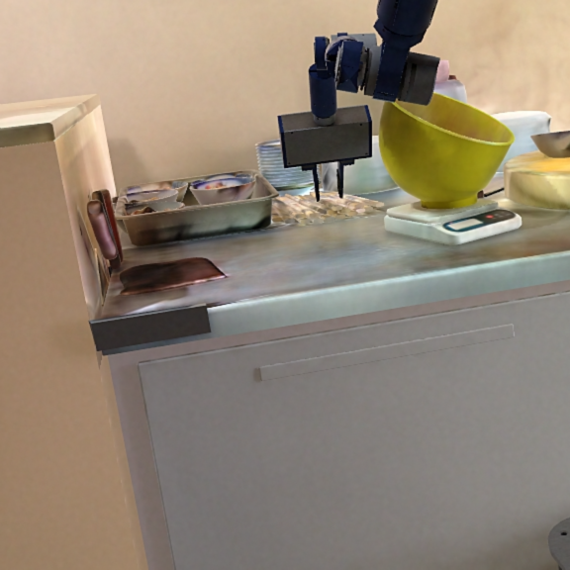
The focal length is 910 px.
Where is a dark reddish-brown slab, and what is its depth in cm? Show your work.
Location: (138, 276)
Edge pixels: (121, 282), (217, 267)
Apparent span = √((217 - 121)² + (282 - 267)²) = 97 px
True span ≈ 13.6 cm
Distance = focal length × true span / apparent span = 910 × 13.6 / 97 = 127.6 cm
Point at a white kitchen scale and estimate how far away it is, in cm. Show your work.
Location: (452, 220)
Edge pixels: (385, 224), (521, 220)
Apparent span = √((521 - 385)² + (224 - 220)²) = 136 px
True span ≈ 21.5 cm
Distance = focal length × true span / apparent span = 910 × 21.5 / 136 = 143.9 cm
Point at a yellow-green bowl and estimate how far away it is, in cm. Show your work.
Location: (415, 145)
Edge pixels: (380, 117), (490, 181)
Apparent span = √((490 - 380)² + (181 - 117)²) = 127 px
True span ≈ 19.3 cm
Distance = focal length × true span / apparent span = 910 × 19.3 / 127 = 138.3 cm
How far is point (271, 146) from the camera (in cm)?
180.9
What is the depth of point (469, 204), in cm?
140.7
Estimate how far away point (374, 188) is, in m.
1.81
